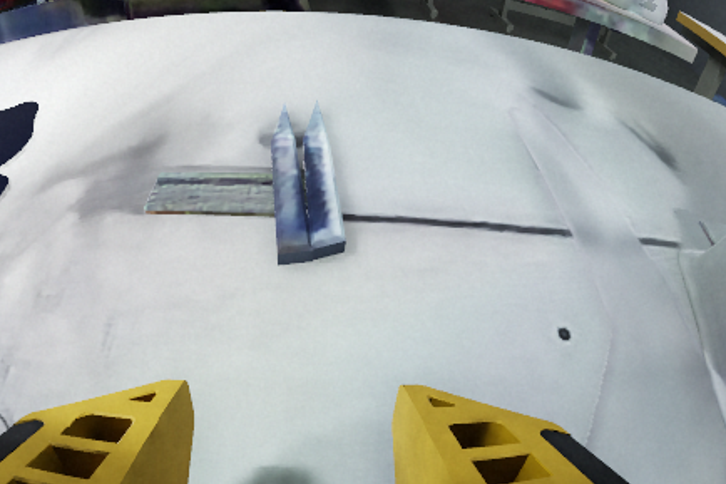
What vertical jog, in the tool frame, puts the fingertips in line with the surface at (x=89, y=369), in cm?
down: 1.6 centimetres
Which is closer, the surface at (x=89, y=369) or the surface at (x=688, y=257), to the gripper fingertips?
the surface at (x=89, y=369)
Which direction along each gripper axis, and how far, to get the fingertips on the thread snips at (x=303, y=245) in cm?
right: 0.2 centimetres; up: 0.7 centimetres; forward: 6.3 centimetres
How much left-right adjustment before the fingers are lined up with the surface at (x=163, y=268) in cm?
left: 4.8 centimetres
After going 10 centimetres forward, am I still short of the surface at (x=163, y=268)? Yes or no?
no
